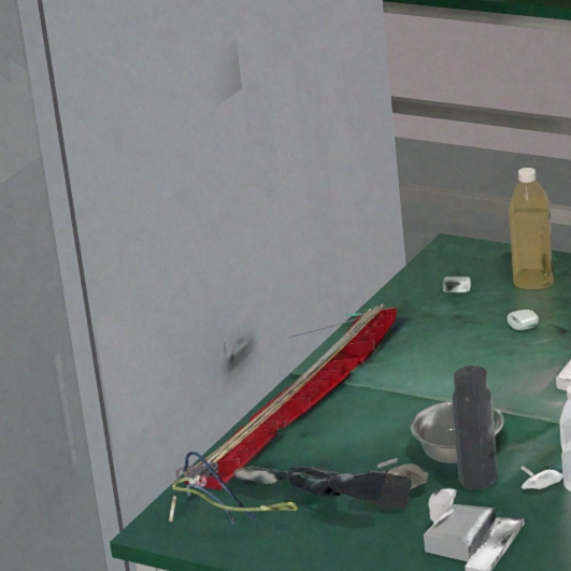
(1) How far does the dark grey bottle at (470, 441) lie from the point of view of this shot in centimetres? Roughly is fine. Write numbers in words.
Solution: four hundred one centimetres
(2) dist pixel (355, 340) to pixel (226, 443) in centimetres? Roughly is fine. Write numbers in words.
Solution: forty-two centimetres
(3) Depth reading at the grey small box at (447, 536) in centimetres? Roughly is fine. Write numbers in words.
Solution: three hundred eighty-eight centimetres
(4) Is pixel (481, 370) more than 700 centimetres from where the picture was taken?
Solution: no
